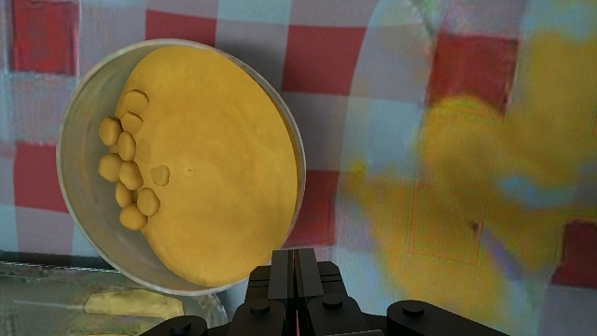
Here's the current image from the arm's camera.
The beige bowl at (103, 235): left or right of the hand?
Left
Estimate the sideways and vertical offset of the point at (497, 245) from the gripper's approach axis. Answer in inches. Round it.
4 inches right, 1 inch down
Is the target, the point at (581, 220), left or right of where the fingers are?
Right
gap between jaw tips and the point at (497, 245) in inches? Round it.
6 inches
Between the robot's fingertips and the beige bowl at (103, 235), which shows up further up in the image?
The beige bowl at (103, 235)
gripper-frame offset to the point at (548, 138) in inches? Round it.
5 inches right; 1 inch up; 4 inches forward
